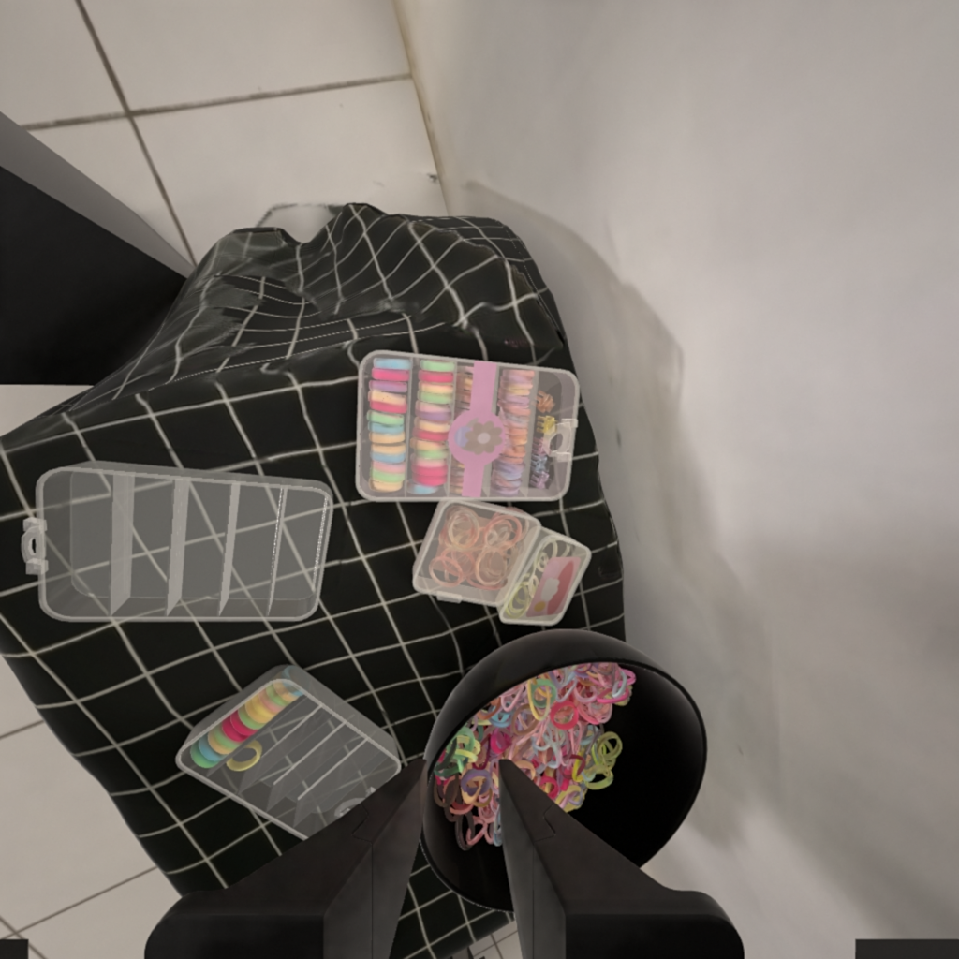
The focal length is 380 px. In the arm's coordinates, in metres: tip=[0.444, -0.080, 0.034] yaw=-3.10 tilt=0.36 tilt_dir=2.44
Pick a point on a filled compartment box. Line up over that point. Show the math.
Filled compartment box: at (461, 413)
Going straight down, the gripper lands at: (419, 589)
Gap right in the picture ≈ 0.023 m
Gap up in the picture ≈ 0.113 m
Picture right, in the arm's axes = (cos(yaw), sin(yaw)) = (cos(-3.10), sin(-3.10)) = (-0.999, -0.042)
Picture up, in the arm's axes = (-sin(yaw), cos(yaw)) = (0.042, -0.999)
Move = gap right * picture right + gap up * picture up = 0.023 * (-0.999, -0.042) + 0.113 * (0.042, -0.999) = (-0.018, -0.114) m
Target = tip + move = (0.444, -0.080) + (-0.018, -0.114) = (0.426, -0.194) m
Length of the move = sqrt((-0.018)^2 + (-0.114)^2) = 0.115 m
Lined up before moving (within 0.02 m)? 0.115 >= 0.02, so no
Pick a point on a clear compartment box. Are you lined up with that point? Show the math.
Clear compartment box: at (303, 767)
Going straight down, the gripper lands at: (419, 589)
Gap right in the picture ≈ -0.082 m
Gap up in the picture ≈ -0.119 m
Picture right, in the arm's axes = (cos(yaw), sin(yaw)) = (cos(-3.10), sin(-3.10)) = (-0.999, -0.042)
Picture up, in the arm's axes = (-sin(yaw), cos(yaw)) = (0.042, -0.999)
Move = gap right * picture right + gap up * picture up = -0.082 * (-0.999, -0.042) + (-0.119) * (0.042, -0.999) = (0.077, 0.122) m
Target = tip + move = (0.444, -0.080) + (0.077, 0.122) = (0.521, 0.042) m
Length of the move = sqrt(0.077^2 + 0.122^2) = 0.144 m
Lined up (within 0.02 m)? 0.144 >= 0.02, so no
